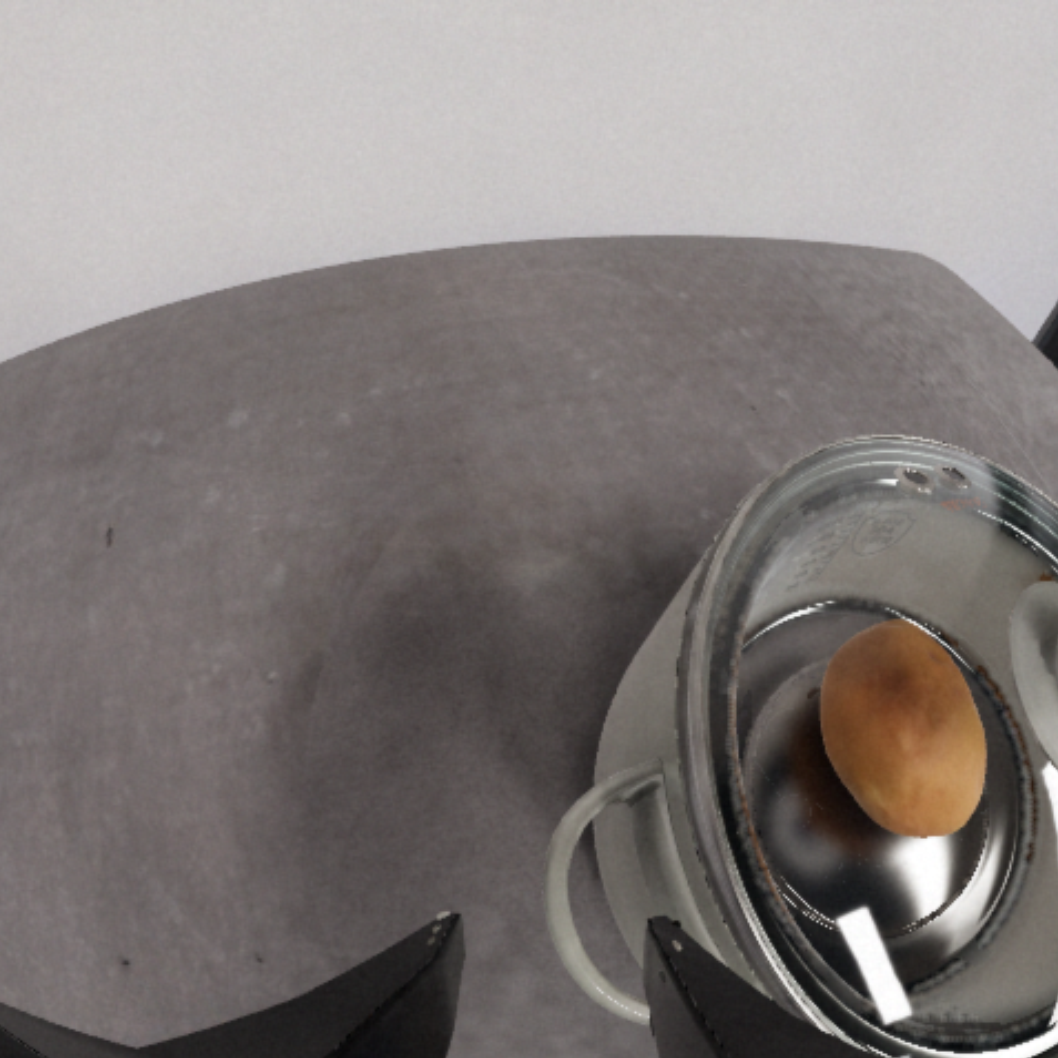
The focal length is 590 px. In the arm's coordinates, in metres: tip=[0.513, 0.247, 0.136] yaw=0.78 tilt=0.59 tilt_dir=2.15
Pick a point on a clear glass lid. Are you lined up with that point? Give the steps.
Clear glass lid: at (985, 682)
Spot straight below the gripper: (518, 922)
Error right in the image ≈ 0.108 m
Error up in the image ≈ 0.049 m
Image right, in the arm's axes = (cos(yaw), sin(yaw)) = (cos(0.78), sin(0.78)) = (0.711, 0.703)
Image up, in the arm's axes = (-sin(yaw), cos(yaw)) = (-0.703, 0.711)
Move = error right · image right + error up · image up = 0.108 · (0.711, 0.703) + 0.049 · (-0.703, 0.711) = (0.042, 0.111) m
Target = tip + move = (0.513, 0.247) + (0.042, 0.111) = (0.555, 0.358) m
Length of the move = √(0.042² + 0.111²) = 0.119 m
Lined up (within 0.02 m)? 0.119 ≥ 0.02, so no
